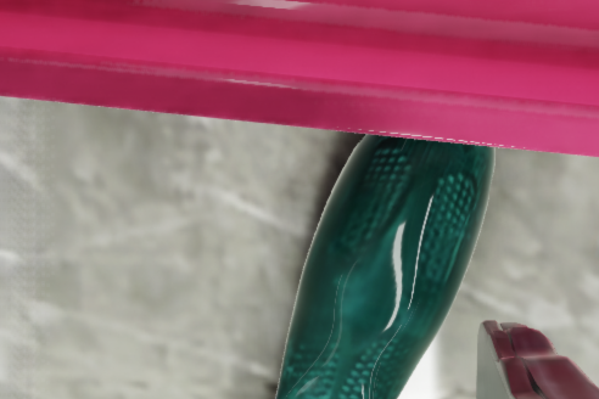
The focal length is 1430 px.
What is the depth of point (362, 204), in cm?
24.0
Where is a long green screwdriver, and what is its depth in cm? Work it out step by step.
Position in the image: (425, 190)
Opposite edges: (296, 296), (432, 341)
Size in the image = √((432 − 296)² + (341 − 296)²) = 143 px
Physical size ≈ 2.5 cm
Distance from the camera = focal length × physical size ÷ size in the image = 1430 × 2.5 ÷ 143 = 25.0 cm
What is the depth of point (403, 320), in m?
0.240
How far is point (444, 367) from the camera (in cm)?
26.7
